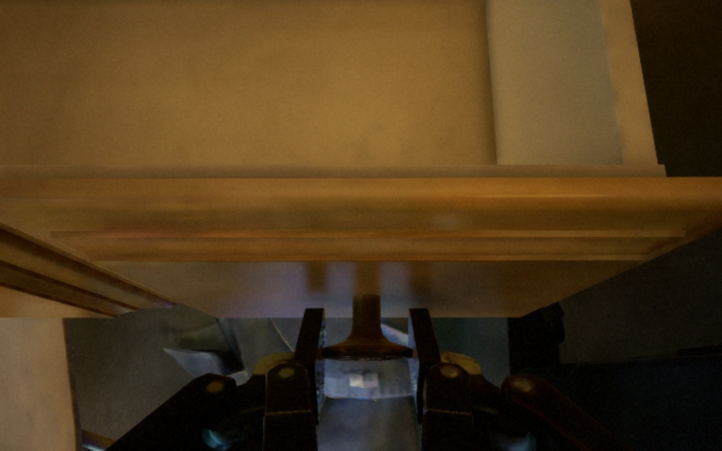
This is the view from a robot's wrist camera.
- The point at [505, 447] vs the point at [469, 1]: is the first one nearer the camera? (yes/no)
= Yes.
- The point at [550, 112] vs the point at [513, 255]: is the first one nearer the camera? (yes/no)
= No.
- The point at [121, 408] vs the point at [381, 96]: is the first one nearer the camera? (yes/no)
= No.
- How far off is the point at [654, 206] from whoever took this picture? I need it in cm. Number only.
= 11.0
